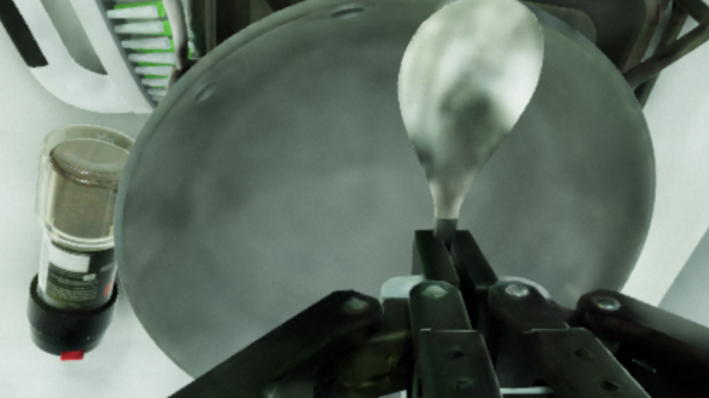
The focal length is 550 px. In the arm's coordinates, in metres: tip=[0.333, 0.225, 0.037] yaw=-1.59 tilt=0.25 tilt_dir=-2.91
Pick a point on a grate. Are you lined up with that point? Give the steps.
Grate: pixel (667, 57)
Spot straight below the gripper: (398, 145)
Gap right in the image ≈ 0.110 m
Gap up in the image ≈ 0.035 m
Image right, in the arm's axes = (cos(yaw), sin(yaw)) = (cos(-1.59), sin(-1.59)) = (-0.019, -1.000)
Image up, in the arm's axes = (-sin(yaw), cos(yaw)) = (1.000, -0.019)
Move = gap right × image right + gap up × image up = 0.110 × (-0.019, -1.000) + 0.035 × (1.000, -0.019) = (0.033, -0.111) m
New position = tip + move = (0.333, 0.225) + (0.033, -0.111) = (0.366, 0.114) m
Length of the move = √(0.033² + (-0.111)²) = 0.116 m
Lined up (within 0.02 m)? 0.116 ≥ 0.02, so no
